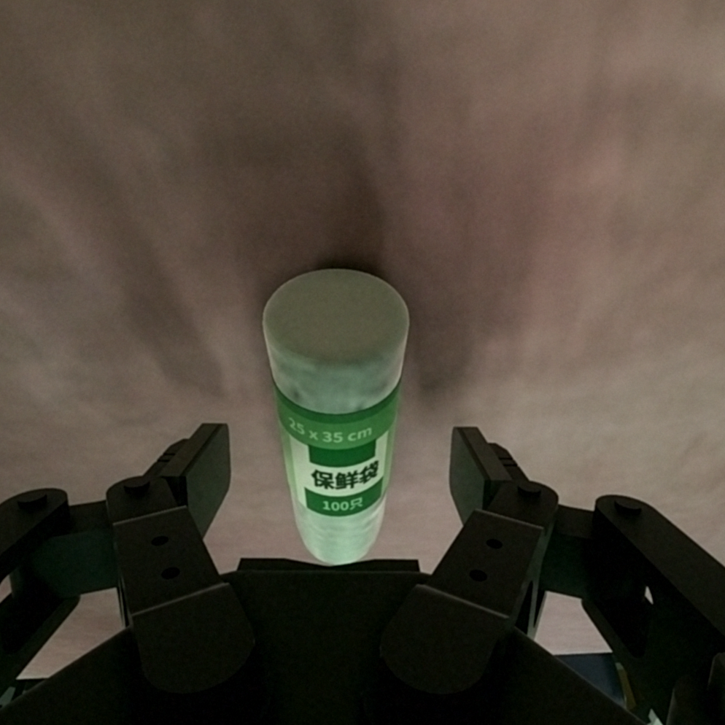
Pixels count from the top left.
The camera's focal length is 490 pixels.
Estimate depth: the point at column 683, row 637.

Approx. 7.6 centimeters.

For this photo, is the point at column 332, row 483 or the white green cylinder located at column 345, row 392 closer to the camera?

The white green cylinder located at column 345, row 392.

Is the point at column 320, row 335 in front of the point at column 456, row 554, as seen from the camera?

Nope.

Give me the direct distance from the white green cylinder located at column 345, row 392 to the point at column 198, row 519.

Approx. 5.0 centimeters.

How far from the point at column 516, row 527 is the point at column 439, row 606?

Approx. 2.8 centimeters.

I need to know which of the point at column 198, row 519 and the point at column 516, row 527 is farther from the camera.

The point at column 198, row 519.

